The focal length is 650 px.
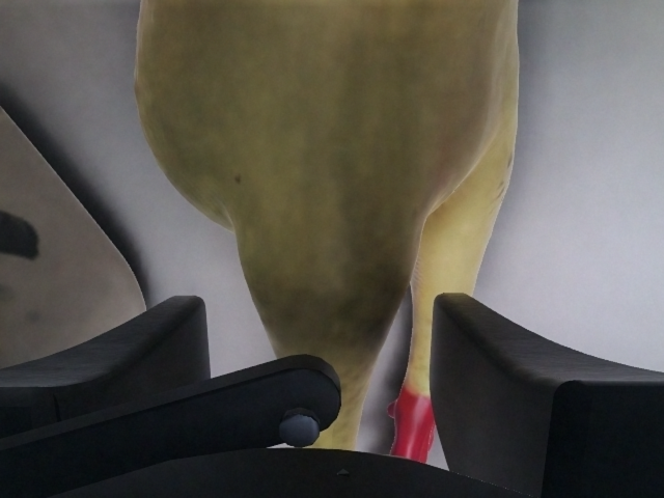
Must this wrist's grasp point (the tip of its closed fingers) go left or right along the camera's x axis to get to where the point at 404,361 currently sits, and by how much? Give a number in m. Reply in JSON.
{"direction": "right", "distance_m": 0.025}

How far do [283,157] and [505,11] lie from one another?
5.4cm

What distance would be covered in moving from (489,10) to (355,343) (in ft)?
0.21

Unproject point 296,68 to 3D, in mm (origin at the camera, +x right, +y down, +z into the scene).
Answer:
(-5, -27, 98)

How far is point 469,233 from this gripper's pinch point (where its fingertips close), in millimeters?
49

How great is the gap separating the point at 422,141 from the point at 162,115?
0.153 feet

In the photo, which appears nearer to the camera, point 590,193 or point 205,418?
point 205,418

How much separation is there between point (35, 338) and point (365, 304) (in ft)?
0.29

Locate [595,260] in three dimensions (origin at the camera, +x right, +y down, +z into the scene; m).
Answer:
(0.070, 0.003, 0.175)

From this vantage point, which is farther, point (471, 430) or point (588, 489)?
point (471, 430)

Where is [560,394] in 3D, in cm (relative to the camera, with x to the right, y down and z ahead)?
(2.3, 1.4, 6.4)

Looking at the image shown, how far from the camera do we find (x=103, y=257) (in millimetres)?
190

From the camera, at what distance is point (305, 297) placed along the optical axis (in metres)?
0.11

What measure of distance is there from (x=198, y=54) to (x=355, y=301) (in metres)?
0.05

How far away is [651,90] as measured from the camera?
0.15m

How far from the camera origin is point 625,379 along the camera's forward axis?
69 millimetres

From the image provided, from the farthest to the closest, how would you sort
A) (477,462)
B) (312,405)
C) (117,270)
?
(117,270)
(477,462)
(312,405)

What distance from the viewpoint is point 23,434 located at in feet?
0.18

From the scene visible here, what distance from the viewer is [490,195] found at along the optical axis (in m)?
0.15

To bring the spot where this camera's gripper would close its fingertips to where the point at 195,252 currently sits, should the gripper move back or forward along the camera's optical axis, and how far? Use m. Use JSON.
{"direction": "forward", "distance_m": 0.069}

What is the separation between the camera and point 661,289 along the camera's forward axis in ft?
0.57

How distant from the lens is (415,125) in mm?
105

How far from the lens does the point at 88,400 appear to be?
7.2 cm

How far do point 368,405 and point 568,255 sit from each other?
0.08 meters

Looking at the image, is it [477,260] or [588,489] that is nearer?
[588,489]

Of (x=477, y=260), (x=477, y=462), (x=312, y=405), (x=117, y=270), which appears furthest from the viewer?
(x=117, y=270)

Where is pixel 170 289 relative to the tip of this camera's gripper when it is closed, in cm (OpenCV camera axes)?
(-5.0, -0.7, 7.7)
